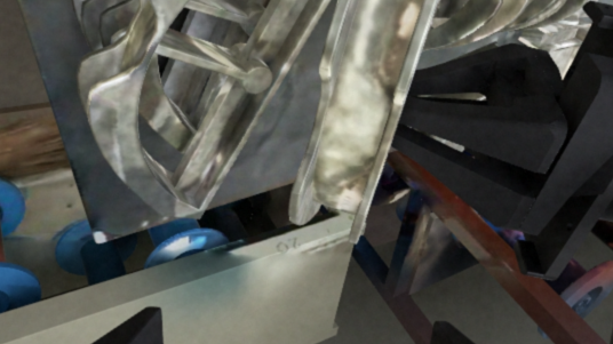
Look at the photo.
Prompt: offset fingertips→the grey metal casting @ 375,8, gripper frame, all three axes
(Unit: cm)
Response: Right: 2.5 centimeters, up: 5.5 centimeters, forward: 9.9 centimeters.

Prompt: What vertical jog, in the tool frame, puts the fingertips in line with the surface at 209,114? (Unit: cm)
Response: Down: 1.4 centimeters.

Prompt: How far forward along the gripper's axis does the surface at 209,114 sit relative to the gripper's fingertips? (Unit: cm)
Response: About 18.8 centimeters.

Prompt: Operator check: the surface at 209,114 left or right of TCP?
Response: Left.

